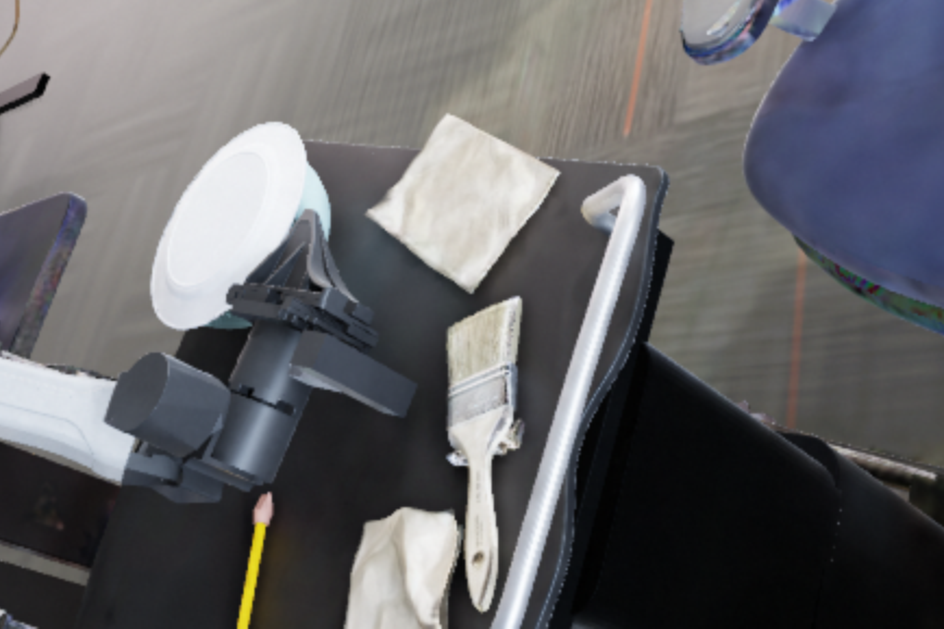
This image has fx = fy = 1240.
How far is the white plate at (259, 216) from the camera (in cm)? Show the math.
Physical size: about 19.1 cm
Opposite edges: (156, 313), (297, 134)
Size in pixels = sqrt((297 - 156)^2 + (313 - 134)^2) = 228 px
Depth = focal length * physical size / size in pixels = 1240 * 19.1 / 228 = 103.9 cm
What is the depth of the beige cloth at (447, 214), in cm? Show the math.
Physical size: about 10.8 cm
Opposite edges: (417, 255), (504, 142)
Size in pixels = sqrt((504 - 417)^2 + (255 - 142)^2) = 143 px
Depth = focal length * physical size / size in pixels = 1240 * 10.8 / 143 = 93.7 cm
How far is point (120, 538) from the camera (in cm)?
105.0
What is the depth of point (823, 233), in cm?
96.5
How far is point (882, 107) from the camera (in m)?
0.99
